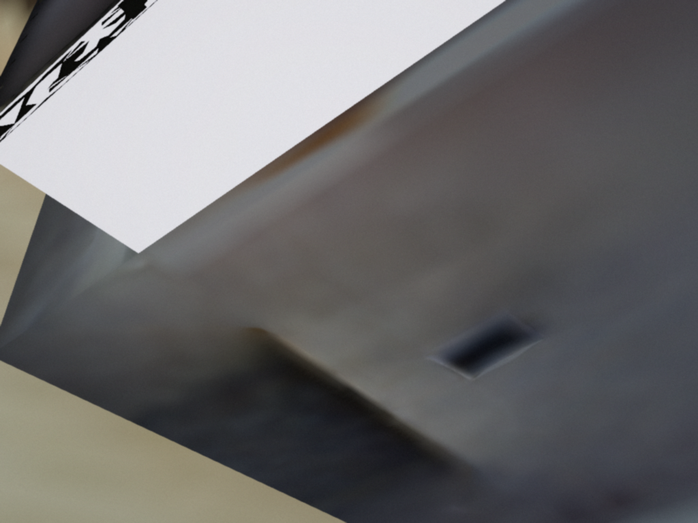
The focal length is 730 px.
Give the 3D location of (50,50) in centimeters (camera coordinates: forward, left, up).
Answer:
(168.2, 69.1, 48.7)

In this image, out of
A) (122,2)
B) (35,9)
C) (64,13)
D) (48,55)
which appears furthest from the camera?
(35,9)

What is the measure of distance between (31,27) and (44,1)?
0.136 metres

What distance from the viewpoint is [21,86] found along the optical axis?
5.497 feet

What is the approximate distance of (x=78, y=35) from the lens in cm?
157.4

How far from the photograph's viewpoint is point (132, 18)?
151.8 centimetres

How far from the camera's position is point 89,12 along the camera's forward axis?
1.623 m

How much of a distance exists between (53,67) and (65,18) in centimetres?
24.8

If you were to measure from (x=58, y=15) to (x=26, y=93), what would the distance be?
0.318 meters

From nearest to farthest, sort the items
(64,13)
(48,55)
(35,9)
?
(48,55), (64,13), (35,9)

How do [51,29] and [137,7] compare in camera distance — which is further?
[51,29]

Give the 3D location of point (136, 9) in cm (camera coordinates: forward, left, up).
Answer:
(150.4, 43.9, 52.2)

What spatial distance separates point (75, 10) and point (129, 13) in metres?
0.314

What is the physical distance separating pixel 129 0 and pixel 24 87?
1.165ft

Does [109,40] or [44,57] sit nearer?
[109,40]

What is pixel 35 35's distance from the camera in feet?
6.256

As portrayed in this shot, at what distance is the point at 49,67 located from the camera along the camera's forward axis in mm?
1594

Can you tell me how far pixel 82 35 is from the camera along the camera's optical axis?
5.081 feet

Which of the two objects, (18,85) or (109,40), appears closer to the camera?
(109,40)

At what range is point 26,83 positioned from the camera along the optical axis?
65.21 inches

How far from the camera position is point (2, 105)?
5.581ft

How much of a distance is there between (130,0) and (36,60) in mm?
381

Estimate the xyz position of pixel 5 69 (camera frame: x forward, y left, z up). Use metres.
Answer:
(1.927, 0.911, 0.508)
